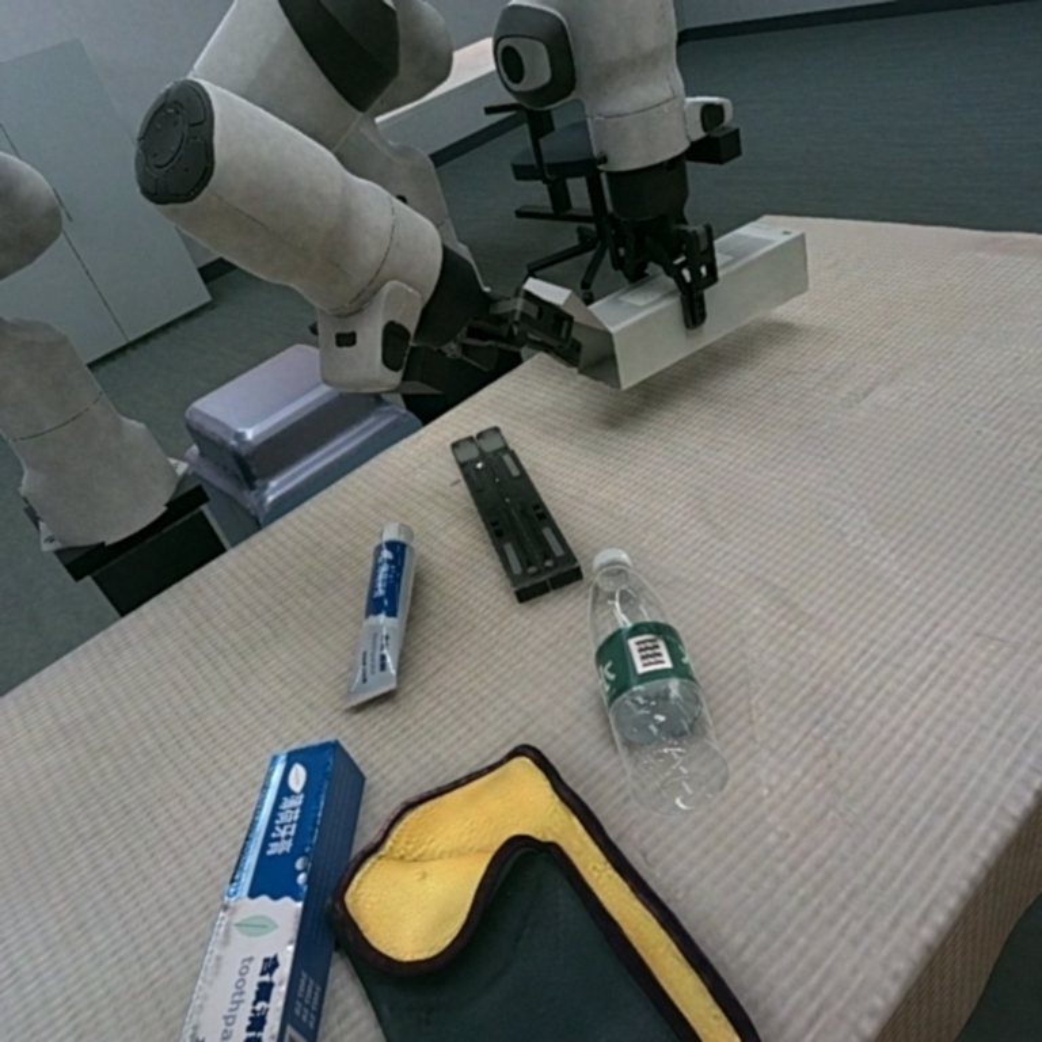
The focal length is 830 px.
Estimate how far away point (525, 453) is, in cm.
89.6
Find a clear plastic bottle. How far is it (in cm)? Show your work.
Pixel: (668, 727)
Endpoints: (605, 701), (694, 671)
Size in pixels = √((694 − 605)² + (701 − 671)²) = 94 px
Physical size ≈ 6.1 cm
Distance from the camera = focal length × physical size / size in pixels = 830 × 6.1 / 94 = 53.9 cm
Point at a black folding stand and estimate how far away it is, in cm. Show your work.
Pixel: (517, 529)
Endpoints: (484, 525), (542, 499)
Size in pixels = √((542 − 484)² + (525 − 499)²) = 64 px
Physical size ≈ 6.0 cm
Distance from the camera = focal length × physical size / size in pixels = 830 × 6.0 / 64 = 77.8 cm
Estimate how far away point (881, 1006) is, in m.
0.407
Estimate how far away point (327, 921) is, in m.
0.496
